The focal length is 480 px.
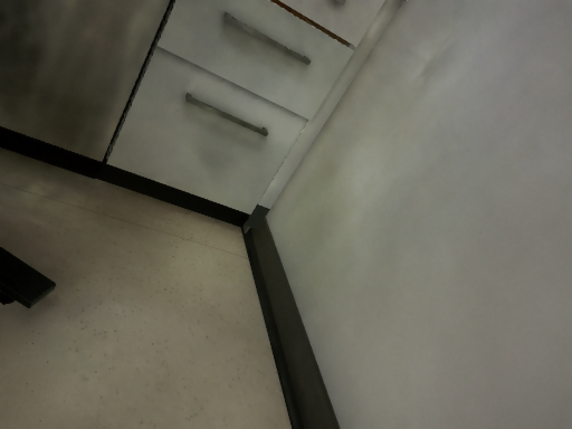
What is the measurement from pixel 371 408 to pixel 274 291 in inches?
19.32

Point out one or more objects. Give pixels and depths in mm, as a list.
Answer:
- drawer (198, 141): 1294 mm

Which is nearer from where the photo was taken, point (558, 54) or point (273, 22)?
point (558, 54)

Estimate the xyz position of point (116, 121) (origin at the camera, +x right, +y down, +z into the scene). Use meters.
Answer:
(-0.431, -0.238, 1.214)

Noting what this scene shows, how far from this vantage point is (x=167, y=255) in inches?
49.55

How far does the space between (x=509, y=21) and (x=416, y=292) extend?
0.518 meters

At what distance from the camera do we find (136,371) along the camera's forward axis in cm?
91.9

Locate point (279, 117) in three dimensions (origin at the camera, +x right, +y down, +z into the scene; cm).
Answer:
(-1.7, -26.6, 130.9)

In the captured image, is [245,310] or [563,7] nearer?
[563,7]

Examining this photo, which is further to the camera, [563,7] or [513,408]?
[563,7]

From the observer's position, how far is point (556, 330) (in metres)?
0.617

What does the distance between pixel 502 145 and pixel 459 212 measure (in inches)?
5.09

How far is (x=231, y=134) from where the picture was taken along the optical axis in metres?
1.305

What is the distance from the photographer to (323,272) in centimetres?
111.1

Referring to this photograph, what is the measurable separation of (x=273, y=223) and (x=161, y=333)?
50.7 cm

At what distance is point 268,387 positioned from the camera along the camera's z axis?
1066 mm

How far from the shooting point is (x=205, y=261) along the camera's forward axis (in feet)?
4.340

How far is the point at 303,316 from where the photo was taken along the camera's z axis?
44.11 inches
